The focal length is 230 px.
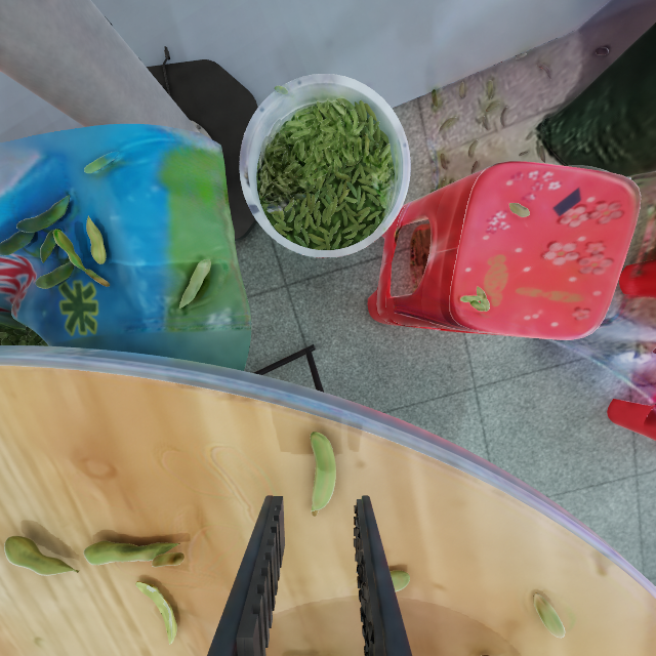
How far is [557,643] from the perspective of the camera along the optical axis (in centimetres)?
15.1

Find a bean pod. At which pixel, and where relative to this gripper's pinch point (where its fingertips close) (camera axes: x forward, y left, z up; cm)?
(324, 456), offset (2.4, -0.2, 1.3)

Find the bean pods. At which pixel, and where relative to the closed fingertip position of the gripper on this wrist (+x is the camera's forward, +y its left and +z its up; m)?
(41, 223), offset (0.093, 0.231, 0.165)

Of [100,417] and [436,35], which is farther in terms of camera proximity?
[436,35]

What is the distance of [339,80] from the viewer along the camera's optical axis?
1.729 feet

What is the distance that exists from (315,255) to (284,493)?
1.748 feet

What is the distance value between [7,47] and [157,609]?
658 millimetres

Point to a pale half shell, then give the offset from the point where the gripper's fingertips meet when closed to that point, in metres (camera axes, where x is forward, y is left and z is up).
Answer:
[170,623], offset (0.051, 0.095, -0.108)

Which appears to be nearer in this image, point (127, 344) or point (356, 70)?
point (127, 344)

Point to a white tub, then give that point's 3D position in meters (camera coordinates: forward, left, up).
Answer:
(305, 84), at (0.526, 0.051, 0.559)

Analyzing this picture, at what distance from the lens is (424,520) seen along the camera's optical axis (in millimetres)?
134

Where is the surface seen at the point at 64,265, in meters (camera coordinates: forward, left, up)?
(0.208, 0.240, 0.056)

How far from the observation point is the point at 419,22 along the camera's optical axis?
27.53 inches

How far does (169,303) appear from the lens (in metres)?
0.213

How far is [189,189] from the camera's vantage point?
197 mm

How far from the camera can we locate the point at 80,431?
12.4 cm

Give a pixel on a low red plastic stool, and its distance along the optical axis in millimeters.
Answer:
(567, 234), 379 millimeters

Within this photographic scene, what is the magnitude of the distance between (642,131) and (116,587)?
1230 mm

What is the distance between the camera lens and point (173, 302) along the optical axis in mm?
213

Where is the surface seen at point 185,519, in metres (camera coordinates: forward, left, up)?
(0.134, 0.083, -0.111)

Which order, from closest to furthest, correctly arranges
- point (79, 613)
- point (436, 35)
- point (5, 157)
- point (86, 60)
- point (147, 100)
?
1. point (79, 613)
2. point (5, 157)
3. point (86, 60)
4. point (147, 100)
5. point (436, 35)

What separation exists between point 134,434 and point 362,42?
1126mm
